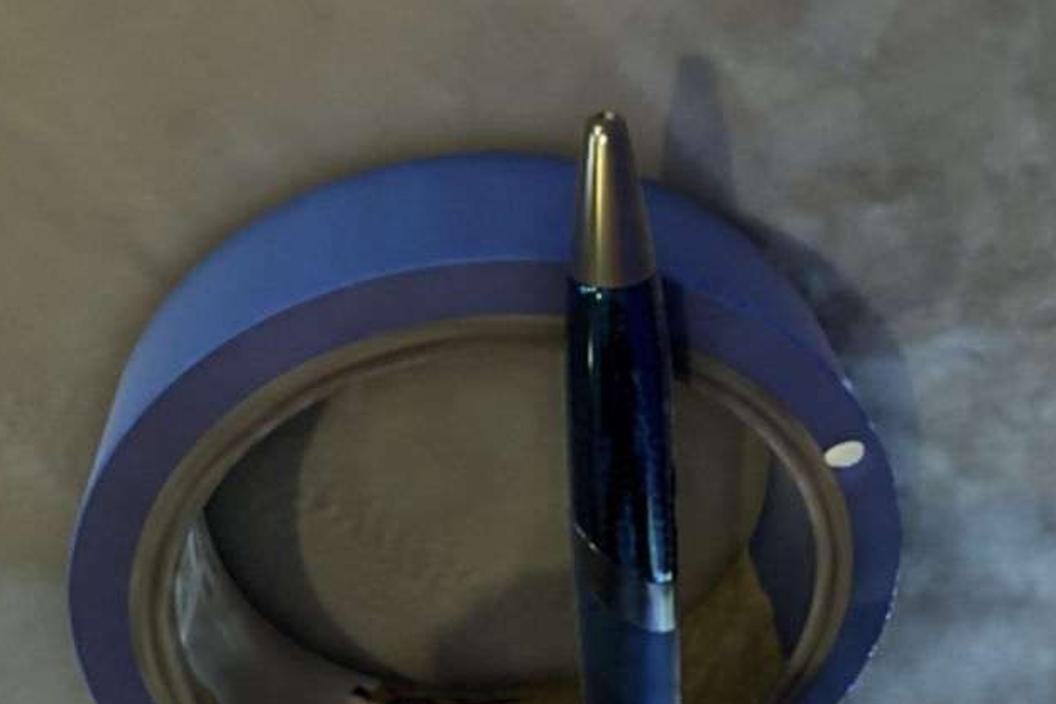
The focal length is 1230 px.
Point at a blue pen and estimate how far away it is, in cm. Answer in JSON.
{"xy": [629, 520], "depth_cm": 12.3}
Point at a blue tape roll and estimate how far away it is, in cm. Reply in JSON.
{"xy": [446, 225], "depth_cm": 12.0}
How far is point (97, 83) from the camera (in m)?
0.12
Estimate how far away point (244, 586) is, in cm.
16.5
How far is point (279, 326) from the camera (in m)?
0.12
